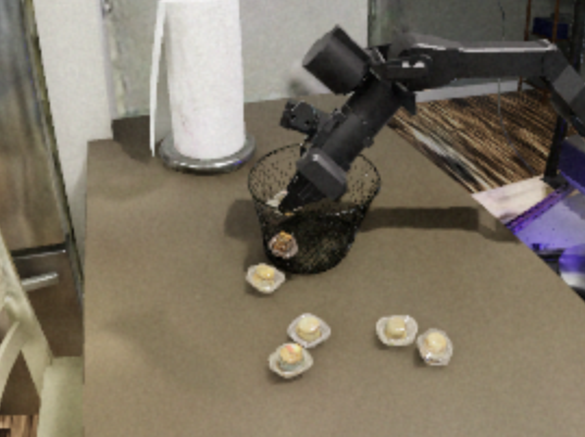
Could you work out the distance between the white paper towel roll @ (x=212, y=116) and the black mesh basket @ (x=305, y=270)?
13.2 inches
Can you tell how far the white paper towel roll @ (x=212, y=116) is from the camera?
32.7 inches
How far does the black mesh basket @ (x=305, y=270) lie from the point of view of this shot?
25.9 inches
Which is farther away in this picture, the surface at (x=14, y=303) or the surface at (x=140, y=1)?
the surface at (x=140, y=1)
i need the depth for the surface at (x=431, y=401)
19.9 inches
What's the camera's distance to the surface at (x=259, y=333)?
22.7 inches
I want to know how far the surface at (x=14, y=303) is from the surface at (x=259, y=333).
18.0 inches
